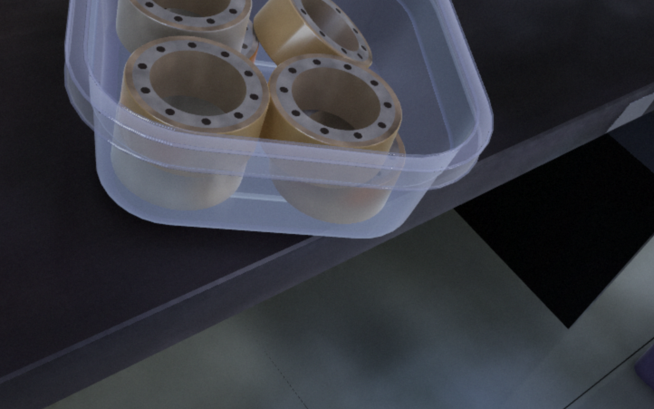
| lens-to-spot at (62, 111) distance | 26.2 cm |
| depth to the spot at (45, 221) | 23.2 cm |
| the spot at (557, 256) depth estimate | 122.5 cm |
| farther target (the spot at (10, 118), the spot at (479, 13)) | the spot at (479, 13) |
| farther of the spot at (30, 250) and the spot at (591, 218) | the spot at (591, 218) |
